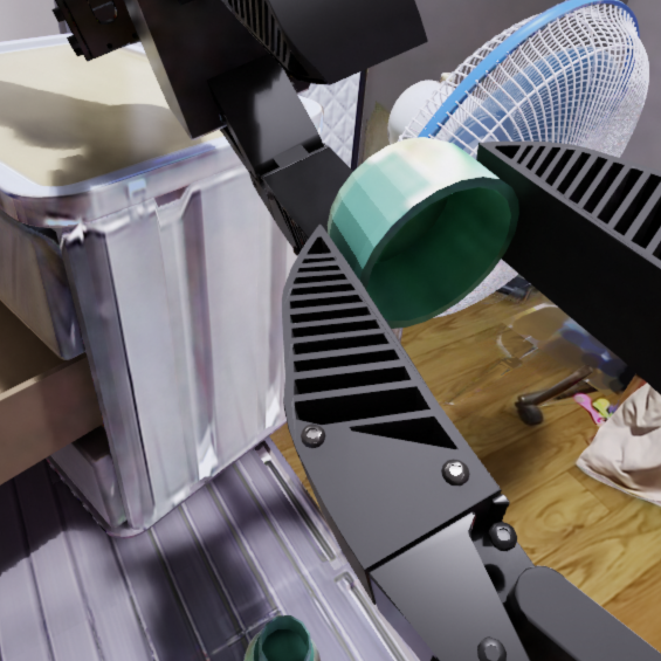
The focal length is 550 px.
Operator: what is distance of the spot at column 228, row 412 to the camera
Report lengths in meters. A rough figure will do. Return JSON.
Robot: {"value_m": 0.55}
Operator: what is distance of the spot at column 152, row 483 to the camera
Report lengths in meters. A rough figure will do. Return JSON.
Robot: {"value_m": 0.50}
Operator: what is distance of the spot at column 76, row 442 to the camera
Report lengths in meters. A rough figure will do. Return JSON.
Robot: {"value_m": 0.47}
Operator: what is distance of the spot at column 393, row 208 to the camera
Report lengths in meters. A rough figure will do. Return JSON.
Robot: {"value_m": 0.10}
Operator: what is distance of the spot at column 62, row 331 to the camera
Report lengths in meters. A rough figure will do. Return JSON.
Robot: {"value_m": 0.37}
